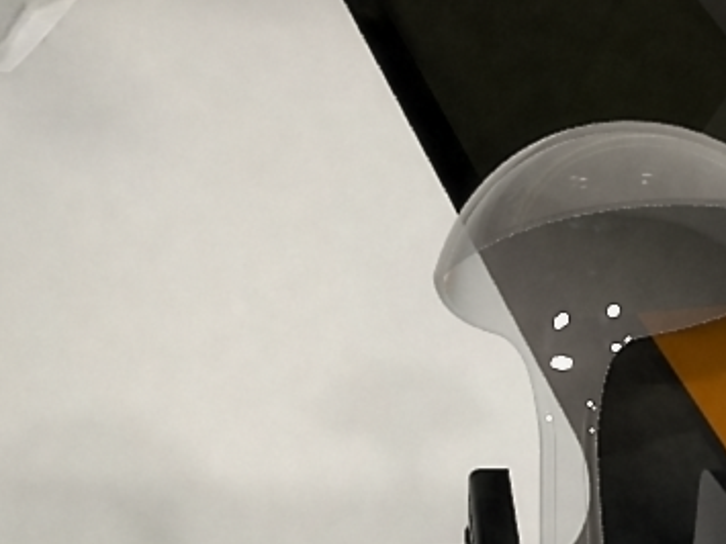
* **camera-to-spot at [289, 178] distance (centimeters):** 39.8
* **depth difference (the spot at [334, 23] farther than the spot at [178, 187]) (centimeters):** 11.7
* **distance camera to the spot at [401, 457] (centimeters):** 31.3
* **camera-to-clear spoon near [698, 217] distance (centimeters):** 15.4
